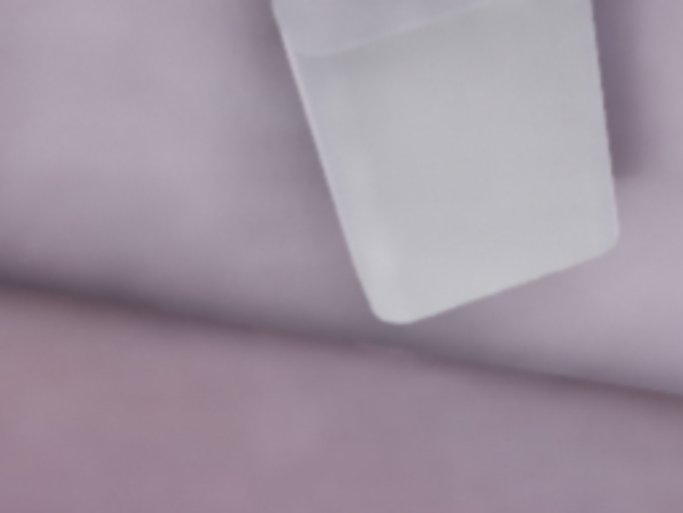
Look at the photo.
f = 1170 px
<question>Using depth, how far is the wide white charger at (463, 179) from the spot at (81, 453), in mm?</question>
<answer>about 68 mm</answer>
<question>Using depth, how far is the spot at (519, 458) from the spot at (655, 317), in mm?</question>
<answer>about 51 mm</answer>
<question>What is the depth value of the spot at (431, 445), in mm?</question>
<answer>about 205 mm</answer>
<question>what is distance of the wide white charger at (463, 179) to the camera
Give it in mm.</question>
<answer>about 172 mm</answer>
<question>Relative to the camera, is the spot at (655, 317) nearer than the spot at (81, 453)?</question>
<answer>no</answer>
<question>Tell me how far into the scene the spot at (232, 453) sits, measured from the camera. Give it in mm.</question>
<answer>about 184 mm</answer>
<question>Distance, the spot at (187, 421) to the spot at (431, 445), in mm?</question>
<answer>about 44 mm</answer>
